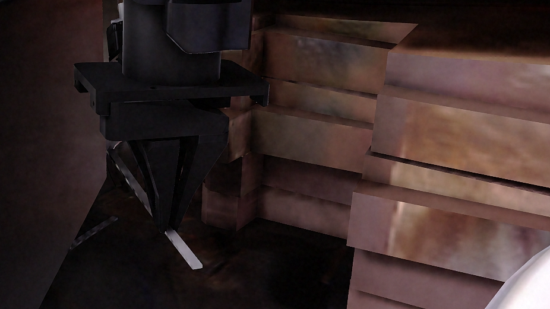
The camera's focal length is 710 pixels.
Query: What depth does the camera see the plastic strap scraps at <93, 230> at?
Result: approx. 65.6 centimeters
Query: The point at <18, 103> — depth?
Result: approx. 41.2 centimeters
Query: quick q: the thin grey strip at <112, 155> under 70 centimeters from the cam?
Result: yes
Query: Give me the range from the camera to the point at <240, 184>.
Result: approx. 64.9 centimeters
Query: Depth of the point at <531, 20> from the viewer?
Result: approx. 59.4 centimeters
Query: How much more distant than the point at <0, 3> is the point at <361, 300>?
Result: approx. 15.4 centimeters
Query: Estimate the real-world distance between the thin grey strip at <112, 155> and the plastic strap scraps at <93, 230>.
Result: approx. 12.9 centimeters
